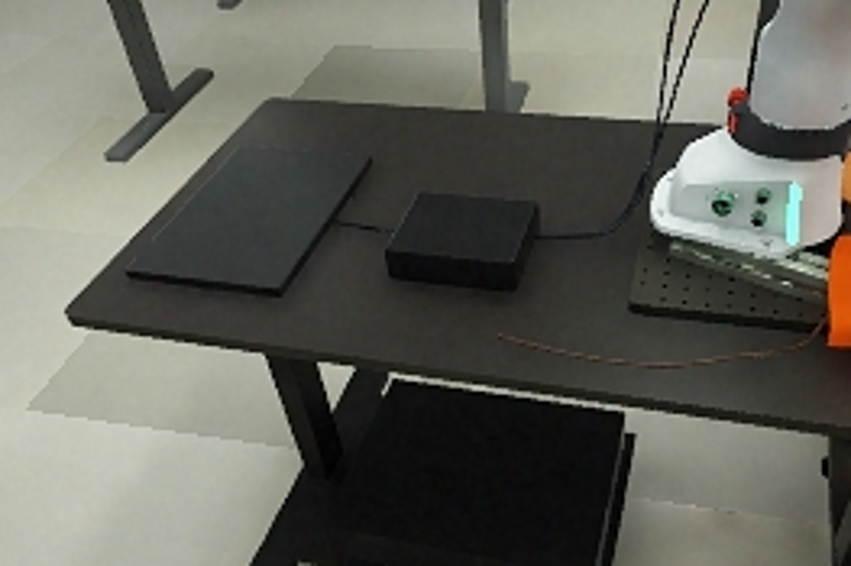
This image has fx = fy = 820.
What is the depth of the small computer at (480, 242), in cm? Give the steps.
Physical size ≈ 17.9 cm
Endpoints: (391, 234), (533, 247)
Size in pixels = sqrt((533 - 391)^2 + (247 - 234)^2) = 143 px
Depth = focal length * physical size / size in pixels = 820 * 17.9 / 143 = 102.6 cm
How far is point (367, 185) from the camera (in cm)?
122.4
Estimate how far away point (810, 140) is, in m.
0.87
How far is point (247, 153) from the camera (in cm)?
128.7
